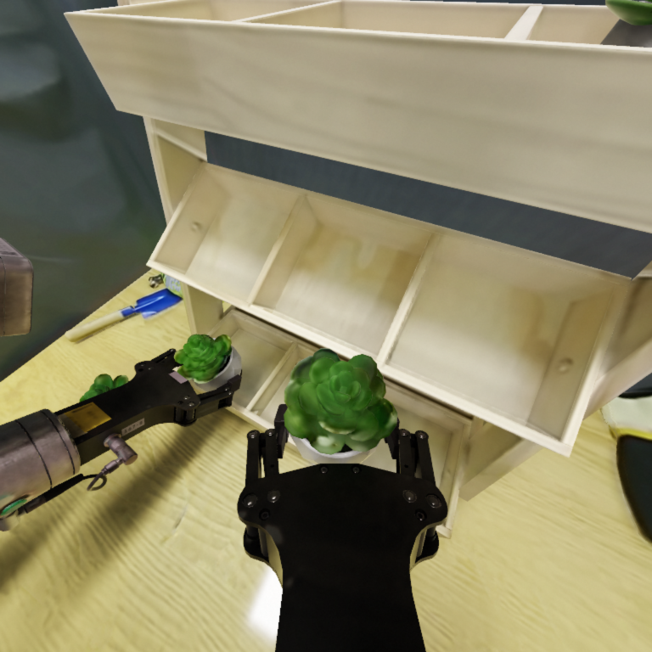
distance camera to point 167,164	249 mm
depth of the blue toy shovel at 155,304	494 mm
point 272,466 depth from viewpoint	130 mm
